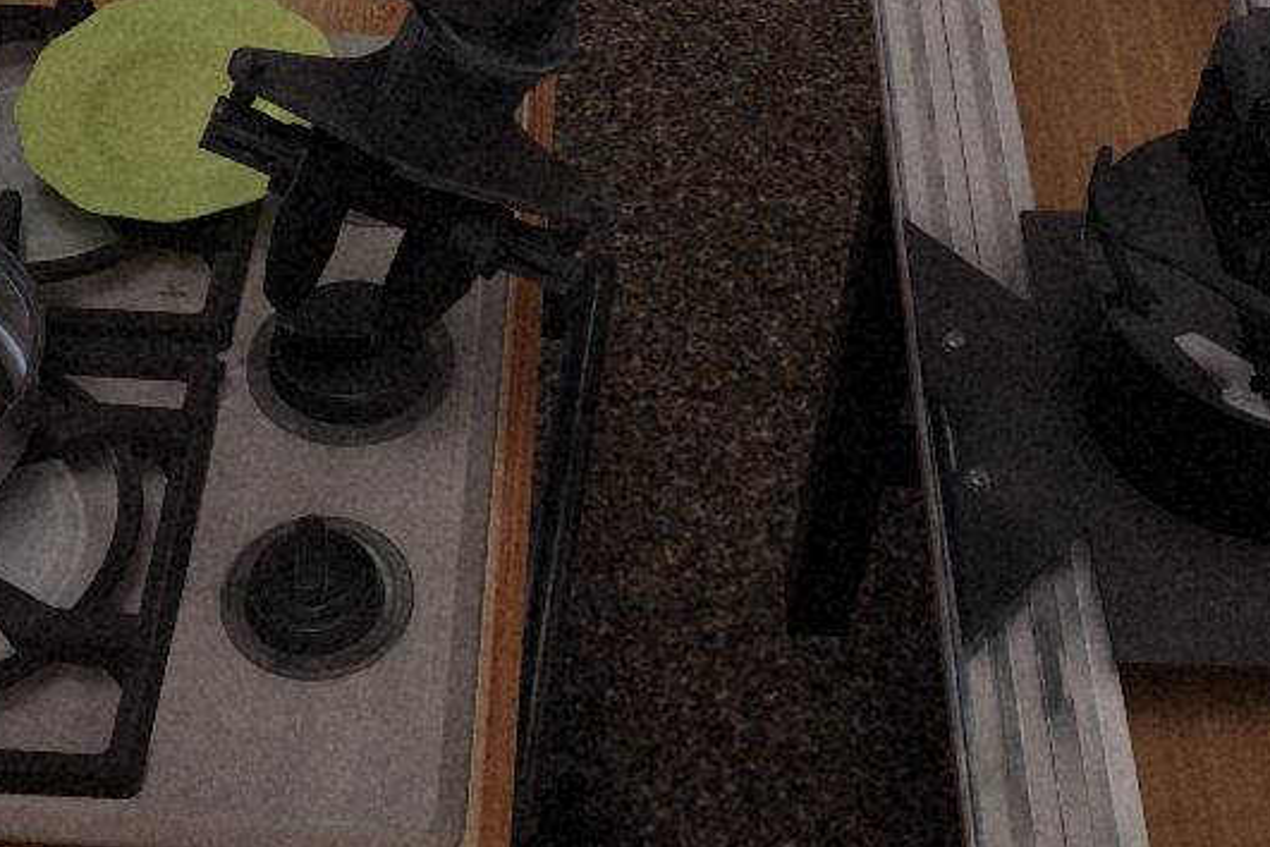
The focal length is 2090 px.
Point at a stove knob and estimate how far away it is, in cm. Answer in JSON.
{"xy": [309, 606], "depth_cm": 51.9}
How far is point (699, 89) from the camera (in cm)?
149.5
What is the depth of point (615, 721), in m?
1.13
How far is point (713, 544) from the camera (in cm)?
121.6
